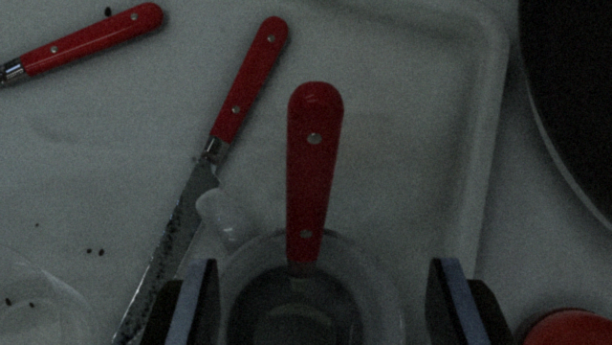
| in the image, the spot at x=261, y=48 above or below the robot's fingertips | Above |
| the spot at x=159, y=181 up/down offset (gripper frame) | Down by 6.1 centimetres |
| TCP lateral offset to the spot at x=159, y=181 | Left by 8.9 centimetres |
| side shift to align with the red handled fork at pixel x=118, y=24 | Left by 11.7 centimetres |
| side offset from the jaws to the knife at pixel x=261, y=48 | Left by 3.1 centimetres |
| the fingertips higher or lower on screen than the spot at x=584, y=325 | Higher |
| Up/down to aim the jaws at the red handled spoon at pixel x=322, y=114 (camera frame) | Up |
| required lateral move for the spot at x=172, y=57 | Left |
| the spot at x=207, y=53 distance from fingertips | 23.4 centimetres |
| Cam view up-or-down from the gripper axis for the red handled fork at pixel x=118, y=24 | Up |
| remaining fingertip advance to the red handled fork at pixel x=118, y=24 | 22.2 centimetres |
